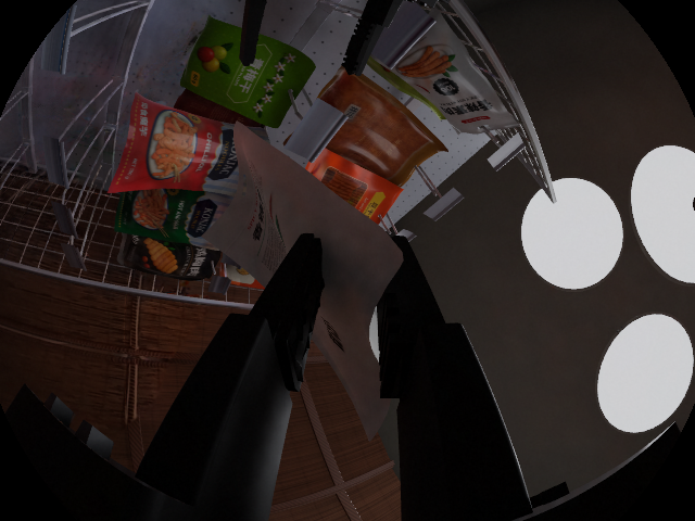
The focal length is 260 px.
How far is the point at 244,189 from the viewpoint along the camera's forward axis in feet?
1.347

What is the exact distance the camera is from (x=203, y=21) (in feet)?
0.948

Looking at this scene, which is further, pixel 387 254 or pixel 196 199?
pixel 196 199

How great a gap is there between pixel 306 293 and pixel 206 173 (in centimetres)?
39.4

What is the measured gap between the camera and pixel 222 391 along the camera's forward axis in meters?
0.023

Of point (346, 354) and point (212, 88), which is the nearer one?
point (346, 354)

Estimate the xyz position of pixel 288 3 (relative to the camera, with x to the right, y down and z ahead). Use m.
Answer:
(-0.114, -0.495, 0.313)

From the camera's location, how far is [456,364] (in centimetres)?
2.6

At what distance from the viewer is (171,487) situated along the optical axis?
0.48 inches

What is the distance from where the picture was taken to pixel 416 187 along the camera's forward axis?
2.810 feet

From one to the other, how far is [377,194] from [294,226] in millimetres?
466

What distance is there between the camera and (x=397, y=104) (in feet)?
1.223

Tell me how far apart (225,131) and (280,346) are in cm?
40.8

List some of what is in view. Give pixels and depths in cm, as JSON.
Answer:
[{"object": "green plum packet", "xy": [274, 66], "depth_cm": 28.7}, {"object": "white wire rack", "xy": [162, 46], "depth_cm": 29.4}, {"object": "red konjac packet", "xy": [162, 150], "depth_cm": 25.1}]

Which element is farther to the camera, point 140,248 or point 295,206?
point 140,248

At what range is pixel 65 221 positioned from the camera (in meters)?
0.245

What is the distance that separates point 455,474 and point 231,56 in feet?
1.351

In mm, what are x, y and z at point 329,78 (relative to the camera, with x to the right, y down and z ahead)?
(-40, -410, 484)
